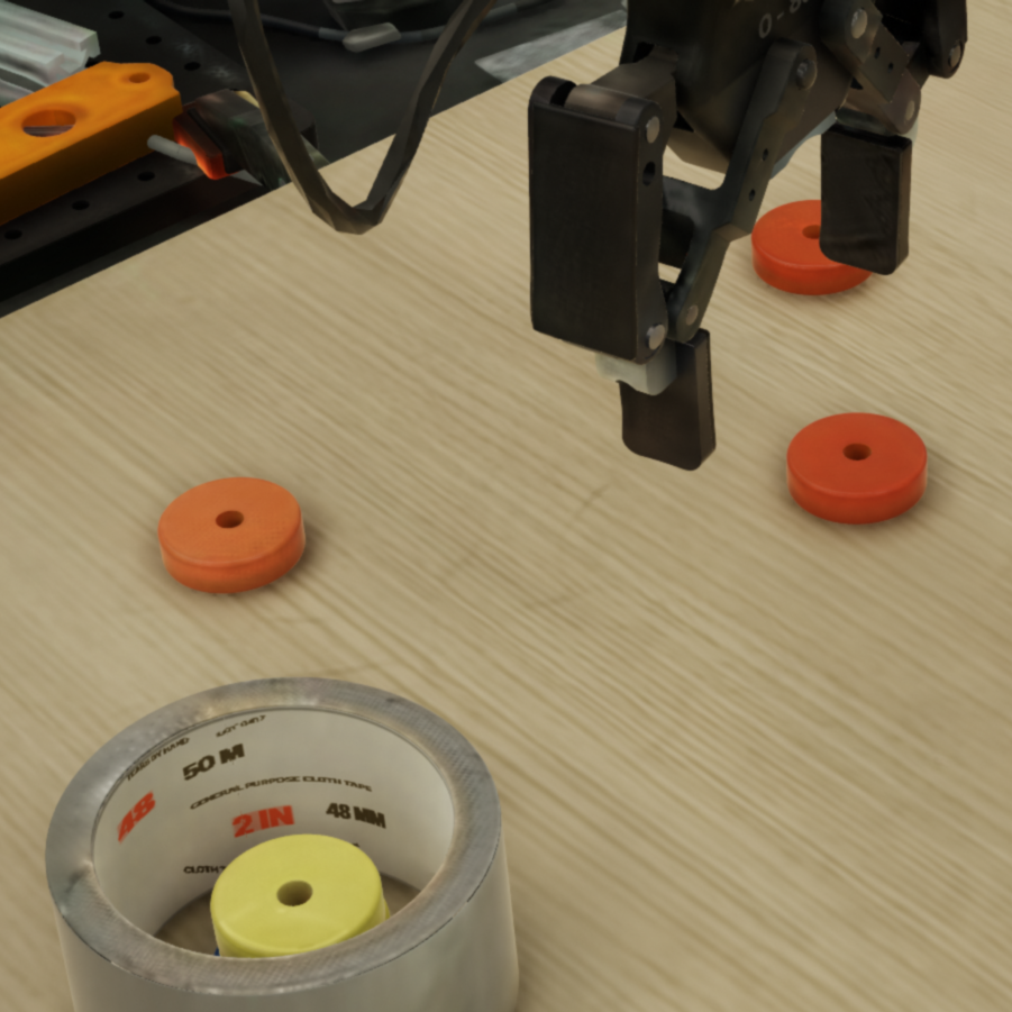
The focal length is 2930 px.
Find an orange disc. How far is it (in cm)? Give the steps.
Location: (874, 467)
Opposite edges: (786, 468), (927, 468)
Size in pixels = 927 - 786 = 141 px
Real size: about 3.7 cm
Depth = focal length * real size / size in pixels = 2930 * 3.7 / 141 = 76.9 cm
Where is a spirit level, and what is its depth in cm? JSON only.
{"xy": [90, 101], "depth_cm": 98.4}
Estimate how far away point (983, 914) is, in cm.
64.7
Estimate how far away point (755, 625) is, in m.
0.728
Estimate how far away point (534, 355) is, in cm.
82.2
